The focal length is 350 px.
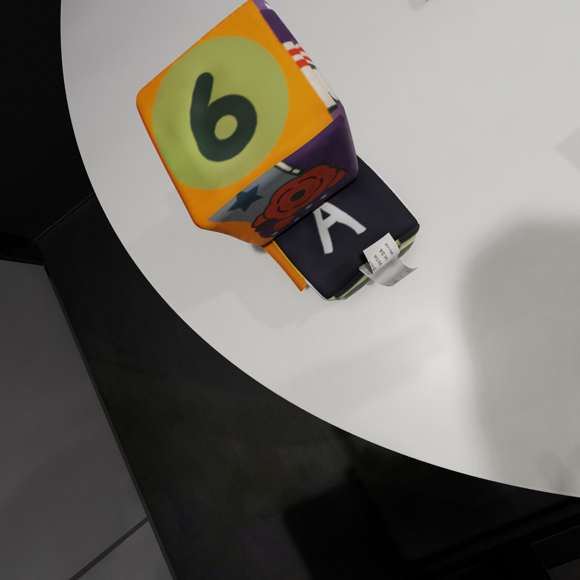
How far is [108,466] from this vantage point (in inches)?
43.63

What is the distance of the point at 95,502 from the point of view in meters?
1.01

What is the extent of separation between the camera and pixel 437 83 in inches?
11.24

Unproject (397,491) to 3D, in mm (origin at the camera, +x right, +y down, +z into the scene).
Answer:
(287, 538, 940)

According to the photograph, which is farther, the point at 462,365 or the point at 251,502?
the point at 251,502

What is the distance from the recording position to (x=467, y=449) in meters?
0.26

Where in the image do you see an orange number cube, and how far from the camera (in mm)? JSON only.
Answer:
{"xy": [248, 99], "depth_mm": 151}

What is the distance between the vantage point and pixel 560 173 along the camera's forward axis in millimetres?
256

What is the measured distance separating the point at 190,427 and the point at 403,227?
110.4cm

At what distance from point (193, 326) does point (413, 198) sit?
222mm

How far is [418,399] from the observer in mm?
271

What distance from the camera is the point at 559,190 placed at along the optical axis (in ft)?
0.84

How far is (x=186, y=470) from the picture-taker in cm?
111.8

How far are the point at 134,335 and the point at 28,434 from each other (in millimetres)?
393

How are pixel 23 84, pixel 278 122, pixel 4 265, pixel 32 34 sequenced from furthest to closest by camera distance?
1. pixel 4 265
2. pixel 23 84
3. pixel 32 34
4. pixel 278 122

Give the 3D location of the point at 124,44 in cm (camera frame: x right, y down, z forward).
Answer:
(-17.8, -26.6, 38.1)

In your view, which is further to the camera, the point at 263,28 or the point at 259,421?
the point at 259,421

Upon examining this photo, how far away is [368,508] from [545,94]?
1.01m
